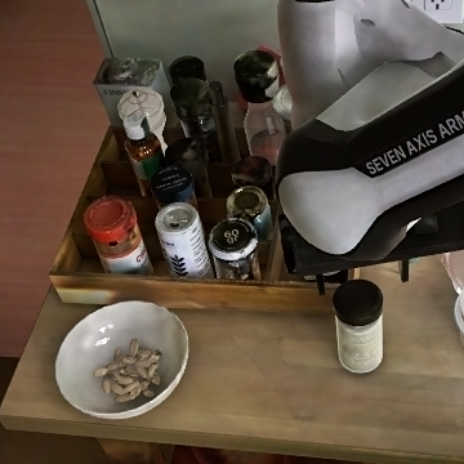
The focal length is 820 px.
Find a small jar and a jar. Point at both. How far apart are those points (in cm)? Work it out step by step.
Small jar: at (253, 273), depth ≈ 94.8 cm
Jar: at (121, 261), depth ≈ 94.3 cm
Offset in the image plane ≈ 15.2 cm
Depth offset = 94.8 - 94.3 = 0.5 cm
Distance = sqrt(offset in the image plane^2 + depth offset^2) = sqrt(15.2^2 + 0.5^2) = 15.2 cm
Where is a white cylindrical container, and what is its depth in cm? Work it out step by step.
Position in the image: (173, 219)
Opposite edges: (162, 248), (203, 237)
Apparent size = sqrt((203 - 162)^2 + (248 - 237)^2) = 42 px
Physical size ≈ 4.7 cm
Depth = focal length * physical size / apparent size = 820 * 4.7 / 42 = 91.8 cm
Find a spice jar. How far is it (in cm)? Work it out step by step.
Position in the image: (365, 340)
Opposite edges: (337, 344), (382, 343)
Apparent size = sqrt((382 - 337)^2 + (344 - 343)^2) = 45 px
Physical size ≈ 4.8 cm
Depth = focal length * physical size / apparent size = 820 * 4.8 / 45 = 87.5 cm
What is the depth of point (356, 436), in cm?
85.4
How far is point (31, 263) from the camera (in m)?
2.236
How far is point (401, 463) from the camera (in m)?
0.856
